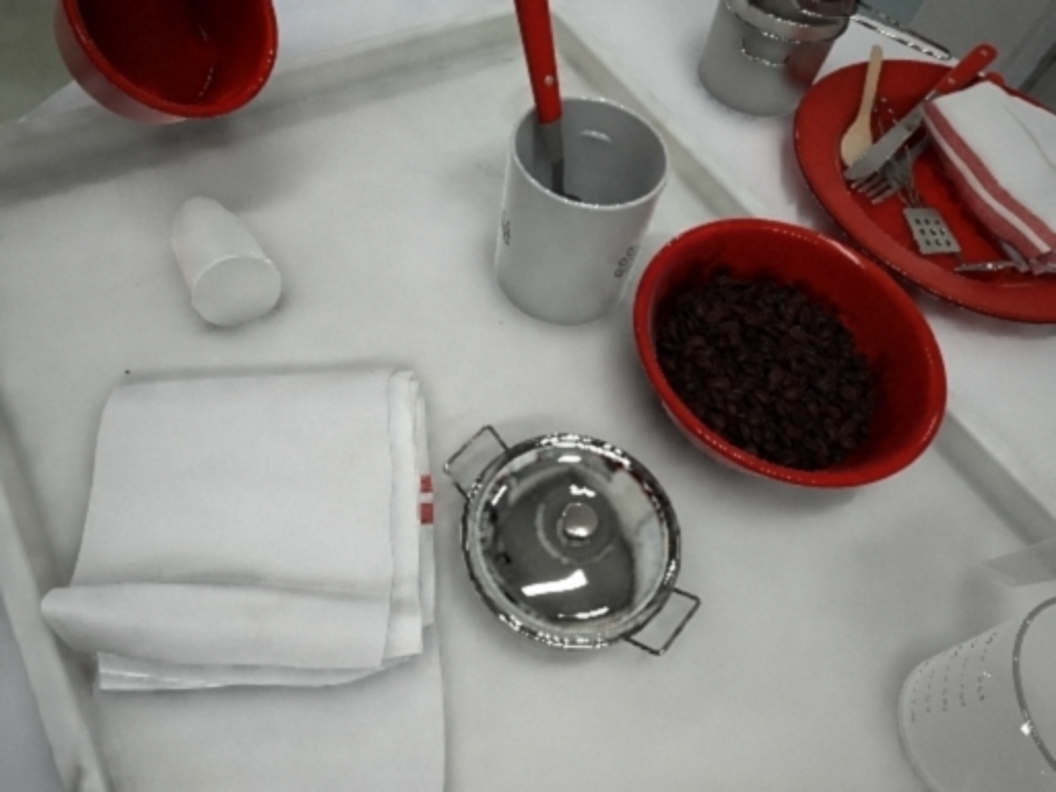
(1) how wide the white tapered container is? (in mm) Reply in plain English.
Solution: To fit around the white tapered container, the fingers should spread 41 mm.
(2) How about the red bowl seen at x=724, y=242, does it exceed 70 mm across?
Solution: yes
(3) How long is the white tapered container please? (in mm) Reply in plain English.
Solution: The overall length of the white tapered container works out to 77 mm.
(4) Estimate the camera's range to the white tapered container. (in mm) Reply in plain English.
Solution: From the viewpoint of this photo, the white tapered container is 367 mm away.
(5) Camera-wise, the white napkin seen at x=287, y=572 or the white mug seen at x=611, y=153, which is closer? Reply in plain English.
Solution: Between the white mug seen at x=611, y=153 and the white napkin seen at x=287, y=572, the nearer to the camera turns out to be the white napkin.
